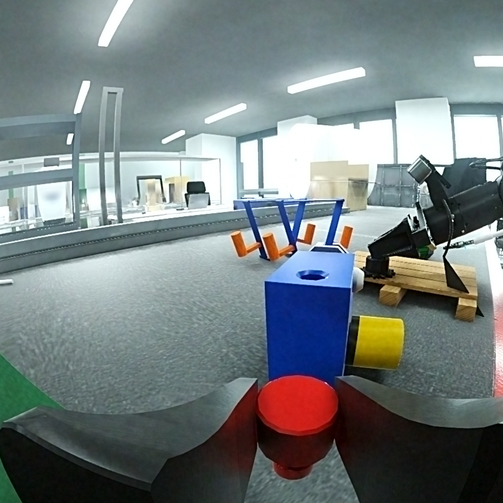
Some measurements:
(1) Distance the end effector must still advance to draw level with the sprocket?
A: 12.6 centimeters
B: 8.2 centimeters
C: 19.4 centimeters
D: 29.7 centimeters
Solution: D
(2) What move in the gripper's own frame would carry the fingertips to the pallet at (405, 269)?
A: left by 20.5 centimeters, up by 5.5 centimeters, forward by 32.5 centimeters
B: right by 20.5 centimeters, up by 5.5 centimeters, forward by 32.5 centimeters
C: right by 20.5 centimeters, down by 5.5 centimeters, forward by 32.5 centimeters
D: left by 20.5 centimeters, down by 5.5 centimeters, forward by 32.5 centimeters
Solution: B
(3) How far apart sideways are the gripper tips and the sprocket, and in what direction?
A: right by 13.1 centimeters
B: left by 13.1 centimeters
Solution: A
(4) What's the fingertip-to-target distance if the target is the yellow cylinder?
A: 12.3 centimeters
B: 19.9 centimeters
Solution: A
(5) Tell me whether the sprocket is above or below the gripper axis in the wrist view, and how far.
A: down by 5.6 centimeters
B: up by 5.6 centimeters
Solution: B
